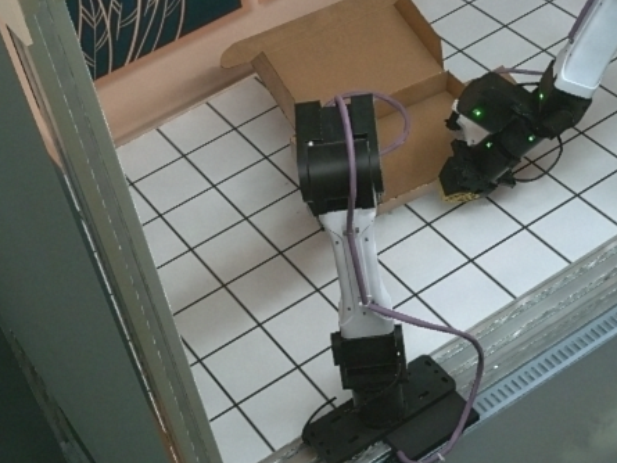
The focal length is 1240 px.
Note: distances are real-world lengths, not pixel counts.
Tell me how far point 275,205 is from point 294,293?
192mm

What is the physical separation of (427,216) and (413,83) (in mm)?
221

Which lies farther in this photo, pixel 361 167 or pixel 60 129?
pixel 361 167

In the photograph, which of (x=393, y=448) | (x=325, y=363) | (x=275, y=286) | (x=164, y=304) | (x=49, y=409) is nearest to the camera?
(x=164, y=304)

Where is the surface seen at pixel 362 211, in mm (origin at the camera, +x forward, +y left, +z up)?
(1363, -59, 22)

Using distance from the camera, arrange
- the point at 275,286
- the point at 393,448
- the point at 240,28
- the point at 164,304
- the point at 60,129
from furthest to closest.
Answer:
the point at 240,28
the point at 275,286
the point at 393,448
the point at 164,304
the point at 60,129

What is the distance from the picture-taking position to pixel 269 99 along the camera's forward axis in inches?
83.33

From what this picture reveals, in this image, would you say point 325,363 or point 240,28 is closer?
point 325,363

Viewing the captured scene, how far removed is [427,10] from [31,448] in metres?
1.257

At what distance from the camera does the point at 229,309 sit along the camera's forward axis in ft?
5.840

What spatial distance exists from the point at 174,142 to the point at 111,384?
104.4 cm

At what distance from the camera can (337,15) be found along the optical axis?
2002 mm

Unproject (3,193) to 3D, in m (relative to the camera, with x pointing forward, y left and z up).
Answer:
(1.063, 0.263, 0.033)

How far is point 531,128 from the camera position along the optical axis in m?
1.711

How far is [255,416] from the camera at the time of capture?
1636 mm

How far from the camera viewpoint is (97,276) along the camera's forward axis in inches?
33.59

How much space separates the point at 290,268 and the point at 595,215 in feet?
1.473

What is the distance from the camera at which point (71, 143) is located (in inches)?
29.64

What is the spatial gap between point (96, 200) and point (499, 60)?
4.630 feet

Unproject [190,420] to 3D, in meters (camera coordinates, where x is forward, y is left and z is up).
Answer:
(0.970, 0.092, -0.148)

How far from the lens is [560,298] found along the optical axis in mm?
1701

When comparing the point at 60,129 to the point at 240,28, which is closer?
the point at 60,129

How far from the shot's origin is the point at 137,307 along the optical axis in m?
0.859
